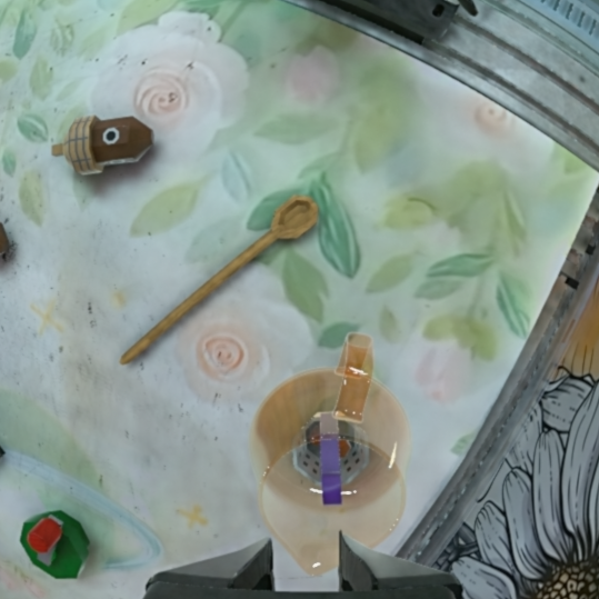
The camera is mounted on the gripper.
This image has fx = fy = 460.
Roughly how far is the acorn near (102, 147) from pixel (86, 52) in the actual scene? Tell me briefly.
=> distance from the acorn near (102, 147) to pixel (86, 52) is roughly 9.6 cm
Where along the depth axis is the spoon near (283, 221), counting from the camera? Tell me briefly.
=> The distance between the lens and the spoon near (283, 221) is 27.9 cm.
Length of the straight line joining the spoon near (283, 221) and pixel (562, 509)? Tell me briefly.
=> Between the spoon near (283, 221) and pixel (562, 509), the distance is 26.3 cm.
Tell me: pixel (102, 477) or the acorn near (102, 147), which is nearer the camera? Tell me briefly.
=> Of pixel (102, 477) and the acorn near (102, 147), the camera is closer to the acorn near (102, 147).
